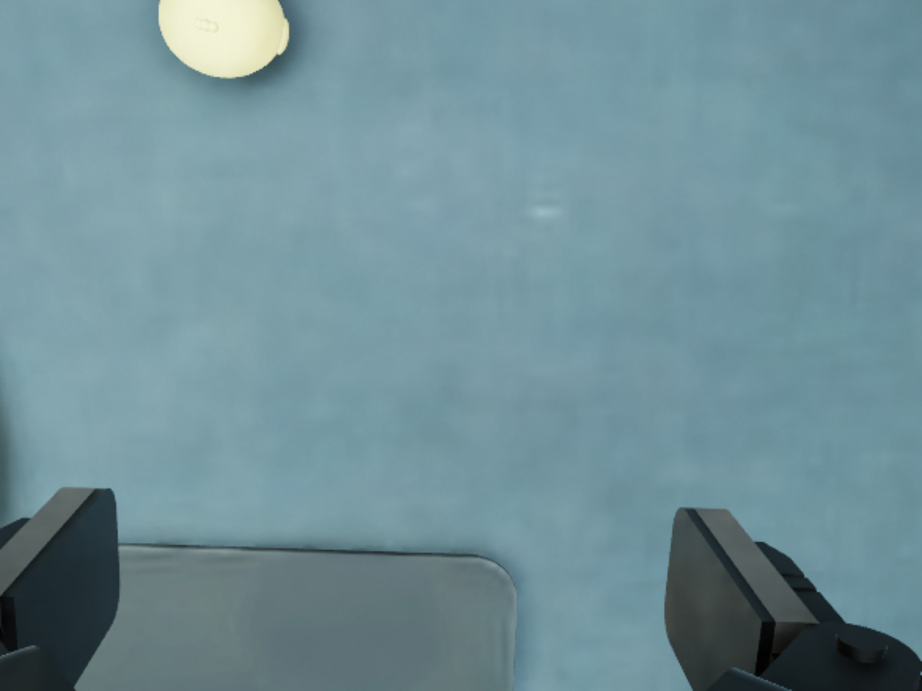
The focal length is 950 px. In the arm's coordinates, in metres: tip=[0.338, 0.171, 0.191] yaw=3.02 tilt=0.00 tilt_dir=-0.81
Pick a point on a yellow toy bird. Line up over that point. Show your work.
Yellow toy bird: pixel (206, 32)
Spot straight below the gripper: (407, 331)
Offset right in the image ≈ -0.056 m
Offset up in the image ≈ 0.086 m
Image right, in the arm's axes = (cos(yaw), sin(yaw)) = (cos(3.02), sin(3.02)) = (-0.993, 0.121)
Image up, in the arm's axes = (-sin(yaw), cos(yaw)) = (-0.121, -0.993)
Move = offset right × image right + offset up × image up = -0.056 × (-0.993, 0.121) + 0.086 × (-0.121, -0.993) = (0.045, -0.092) m
New position = tip + move = (0.338, 0.171) + (0.045, -0.092) = (0.383, 0.079) m
Distance to move = √(0.045² + (-0.092)²) = 0.102 m
Lined up to begin with (within 0.02 m)? 0.102 ≥ 0.02, so no
